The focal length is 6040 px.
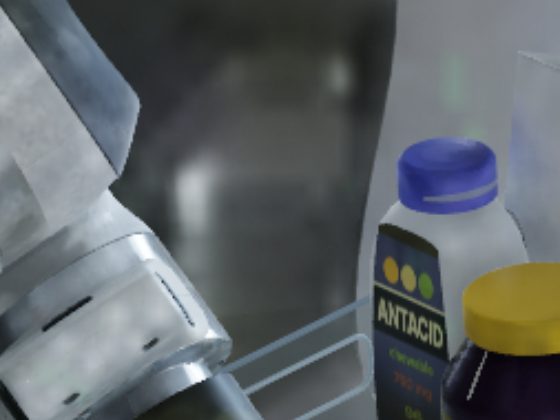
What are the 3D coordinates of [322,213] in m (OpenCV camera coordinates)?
(0.023, 0.002, 3.336)

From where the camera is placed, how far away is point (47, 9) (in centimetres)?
201.1

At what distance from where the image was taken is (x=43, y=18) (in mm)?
2006

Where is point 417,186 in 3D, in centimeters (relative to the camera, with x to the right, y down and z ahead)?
(5.4, -0.9, 236.4)

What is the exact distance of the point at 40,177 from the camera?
6.568 feet

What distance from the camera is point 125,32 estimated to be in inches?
131.04

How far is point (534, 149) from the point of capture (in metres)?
2.383

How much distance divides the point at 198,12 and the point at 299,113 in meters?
0.080

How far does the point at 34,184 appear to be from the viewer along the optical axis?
200.2cm

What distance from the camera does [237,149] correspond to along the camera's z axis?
333.8 centimetres

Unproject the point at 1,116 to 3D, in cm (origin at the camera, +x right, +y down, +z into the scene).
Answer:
(-9.2, -3.1, 199.2)

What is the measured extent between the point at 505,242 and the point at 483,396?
84 mm

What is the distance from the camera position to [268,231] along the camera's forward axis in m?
3.340

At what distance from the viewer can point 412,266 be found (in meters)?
2.378
